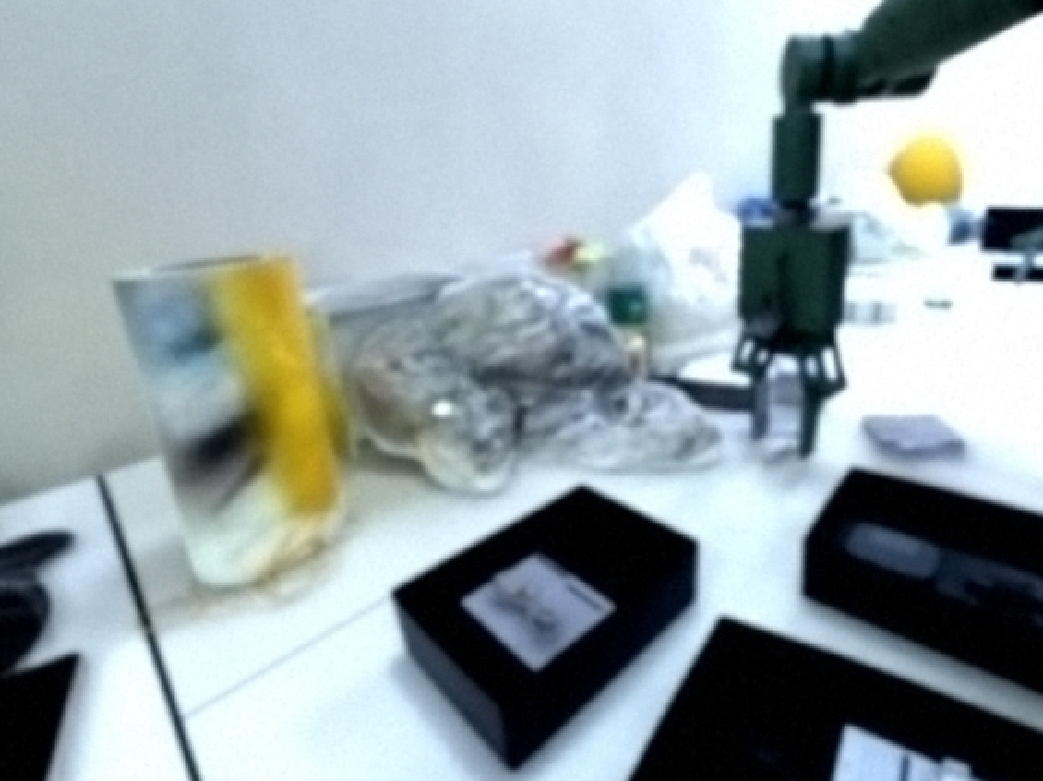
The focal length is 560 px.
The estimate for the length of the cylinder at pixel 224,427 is 10.3 inches.
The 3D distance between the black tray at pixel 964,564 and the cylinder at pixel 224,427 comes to 21.7 inches.
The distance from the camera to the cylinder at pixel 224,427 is 16.1 inches.
